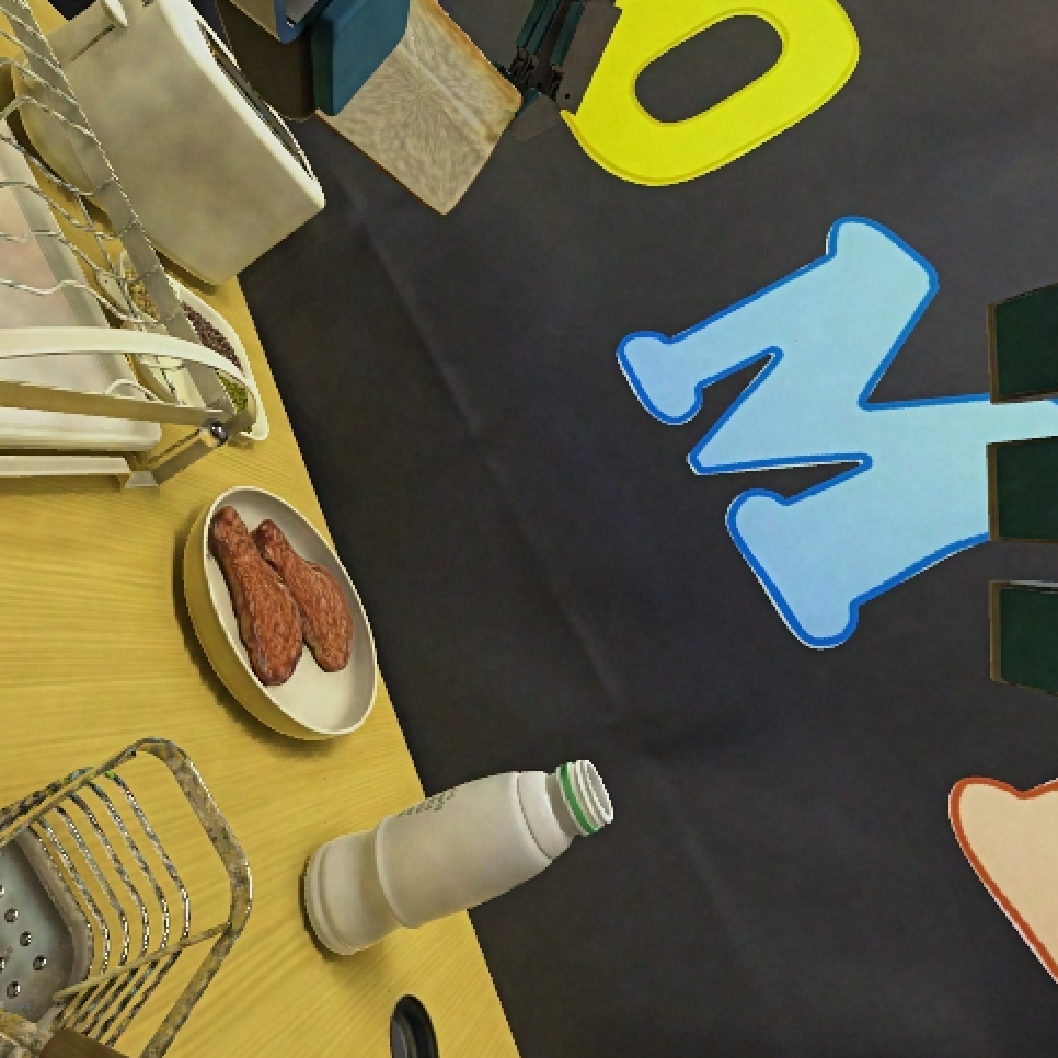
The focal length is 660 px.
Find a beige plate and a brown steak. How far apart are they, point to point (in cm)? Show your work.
Beige plate: at (314, 713), depth ≈ 51.3 cm
Brown steak: at (261, 629), depth ≈ 48.0 cm
Offset in the image plane ≈ 7.8 cm
Depth offset = 51.3 − 48.0 = 3.3 cm
Distance = √(offset in the image plane² + depth offset²) = √(7.8² + 3.3²) = 8.5 cm
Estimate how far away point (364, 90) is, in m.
0.358
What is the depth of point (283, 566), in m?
0.549
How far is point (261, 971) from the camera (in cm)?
35.7
